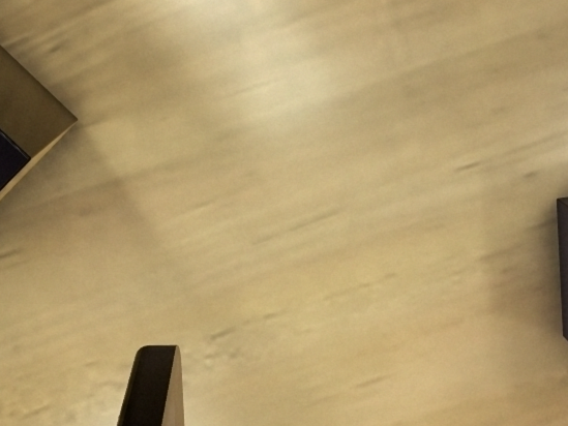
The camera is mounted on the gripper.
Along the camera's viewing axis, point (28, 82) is 266 mm out.
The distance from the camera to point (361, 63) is 281 mm.
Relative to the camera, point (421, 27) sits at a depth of 279 mm.
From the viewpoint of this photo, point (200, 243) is 293 mm away.
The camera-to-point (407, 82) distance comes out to 283 mm.
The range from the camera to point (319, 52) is 279 mm.
